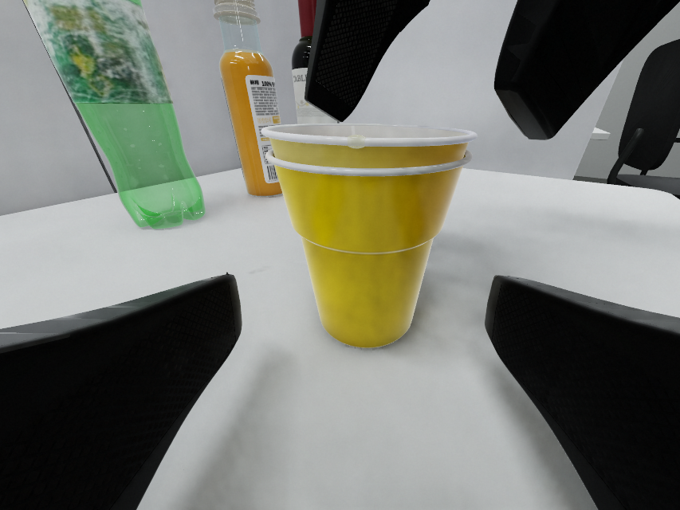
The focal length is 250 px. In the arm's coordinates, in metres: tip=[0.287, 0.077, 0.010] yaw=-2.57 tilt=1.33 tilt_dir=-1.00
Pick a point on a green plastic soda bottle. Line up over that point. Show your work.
Green plastic soda bottle: at (144, 132)
Where the gripper would land: (362, 363)
Gap right in the picture: about -0.165 m
Gap up in the picture: about 0.142 m
Picture right, in the arm's axes = (cos(yaw), sin(yaw)) = (cos(-2.57), sin(-2.57)) = (-0.841, -0.541)
Picture up, in the arm's axes = (-sin(yaw), cos(yaw)) = (0.541, -0.841)
Move = gap right * picture right + gap up * picture up = -0.165 * (-0.841, -0.541) + 0.142 * (0.541, -0.841) = (0.216, -0.030) m
New position = tip + move = (0.287, 0.077) + (0.216, -0.030) = (0.503, 0.047) m
Length of the move = sqrt(0.216^2 + (-0.030)^2) = 0.218 m
Lined up to begin with (within 0.02 m)? 0.218 >= 0.02, so no
